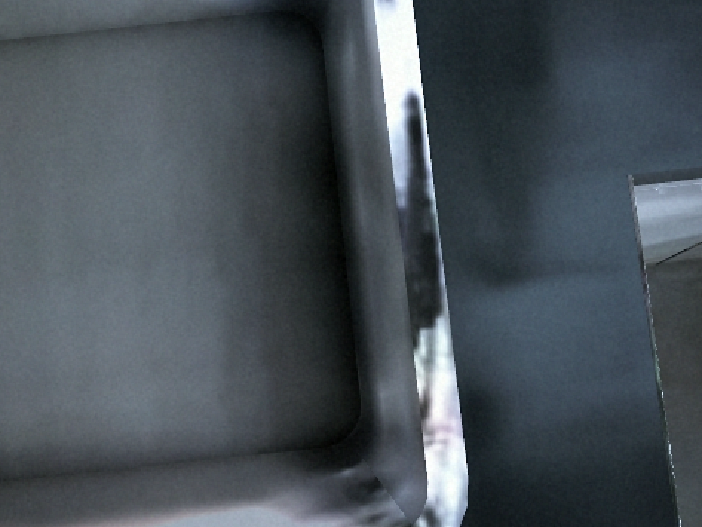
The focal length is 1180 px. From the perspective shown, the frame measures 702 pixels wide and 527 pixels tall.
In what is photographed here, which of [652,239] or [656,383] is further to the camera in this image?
[652,239]

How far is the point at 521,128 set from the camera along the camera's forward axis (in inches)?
23.26

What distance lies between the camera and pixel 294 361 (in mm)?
578

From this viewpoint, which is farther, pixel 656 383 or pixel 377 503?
pixel 656 383

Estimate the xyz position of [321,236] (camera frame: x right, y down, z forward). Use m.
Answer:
(-0.015, -0.013, 0.584)

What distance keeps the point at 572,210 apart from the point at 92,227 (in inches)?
9.41

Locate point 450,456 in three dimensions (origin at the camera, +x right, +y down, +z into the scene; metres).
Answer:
(0.040, 0.077, 0.473)

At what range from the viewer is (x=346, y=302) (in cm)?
58.0

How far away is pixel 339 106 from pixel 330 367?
0.418ft

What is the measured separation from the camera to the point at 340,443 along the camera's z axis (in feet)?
1.875

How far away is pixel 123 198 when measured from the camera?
58.9 centimetres

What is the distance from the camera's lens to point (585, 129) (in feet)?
1.935

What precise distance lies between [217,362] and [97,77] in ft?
0.515

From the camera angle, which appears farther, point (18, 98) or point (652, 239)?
point (652, 239)

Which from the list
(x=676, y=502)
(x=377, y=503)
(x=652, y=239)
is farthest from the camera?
(x=652, y=239)

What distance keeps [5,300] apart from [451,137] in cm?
23.6

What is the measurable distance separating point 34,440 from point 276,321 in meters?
0.131

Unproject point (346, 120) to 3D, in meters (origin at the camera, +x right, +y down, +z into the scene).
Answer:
(-0.002, -0.068, 0.559)

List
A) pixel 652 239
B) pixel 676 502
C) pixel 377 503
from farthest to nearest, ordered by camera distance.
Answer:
pixel 652 239 → pixel 676 502 → pixel 377 503

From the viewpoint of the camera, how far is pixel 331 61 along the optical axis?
1.902 feet

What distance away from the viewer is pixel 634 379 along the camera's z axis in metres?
0.575

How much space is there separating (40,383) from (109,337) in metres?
0.040

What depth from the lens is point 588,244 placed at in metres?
0.583
